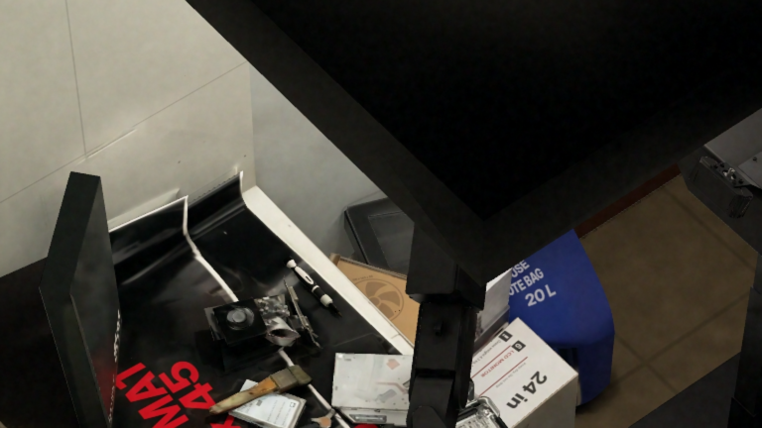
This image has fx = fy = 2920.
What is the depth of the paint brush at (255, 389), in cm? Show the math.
Real span: about 14.0 cm
Edges: (218, 402), (305, 373)
Span in pixels = sqrt((305 - 218)^2 + (402 - 373)^2) = 92 px
Distance = focal length * real span / span in pixels = 2920 * 14.0 / 92 = 444.3 cm
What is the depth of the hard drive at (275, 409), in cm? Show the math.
Real span: about 10.8 cm
Edges: (234, 409), (305, 409)
Span in pixels = 305 - 234 = 71 px
Distance = focal length * real span / span in pixels = 2920 * 10.8 / 71 = 444.2 cm
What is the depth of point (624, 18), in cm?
272.5
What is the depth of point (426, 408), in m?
4.161
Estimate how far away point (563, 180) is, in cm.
261.8
